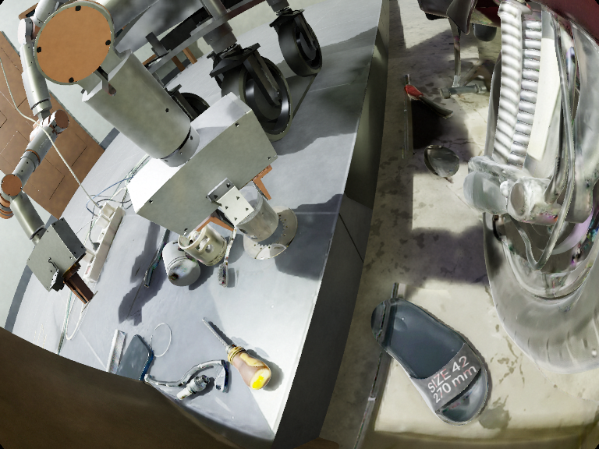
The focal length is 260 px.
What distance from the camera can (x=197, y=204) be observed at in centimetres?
25.5

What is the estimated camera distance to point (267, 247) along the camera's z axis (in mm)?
377

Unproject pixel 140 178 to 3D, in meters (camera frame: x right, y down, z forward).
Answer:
(-0.158, -0.045, 0.217)

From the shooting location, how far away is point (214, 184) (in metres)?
0.25

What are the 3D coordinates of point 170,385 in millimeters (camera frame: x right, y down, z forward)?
(-193, 241, 296)

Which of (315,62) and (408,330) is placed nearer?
(408,330)

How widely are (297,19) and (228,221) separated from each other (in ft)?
1.88

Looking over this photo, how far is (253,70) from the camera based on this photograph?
0.39 m

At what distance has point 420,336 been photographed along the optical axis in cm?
34.9

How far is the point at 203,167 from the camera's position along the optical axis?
223 mm

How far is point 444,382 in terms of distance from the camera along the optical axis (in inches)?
10.36

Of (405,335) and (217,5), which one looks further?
(405,335)

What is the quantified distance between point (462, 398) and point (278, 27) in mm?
904

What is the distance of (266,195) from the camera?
1.118 feet

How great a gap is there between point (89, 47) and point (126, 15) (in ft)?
0.14

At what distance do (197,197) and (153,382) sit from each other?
0.31 m

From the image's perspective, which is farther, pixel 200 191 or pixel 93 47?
pixel 200 191
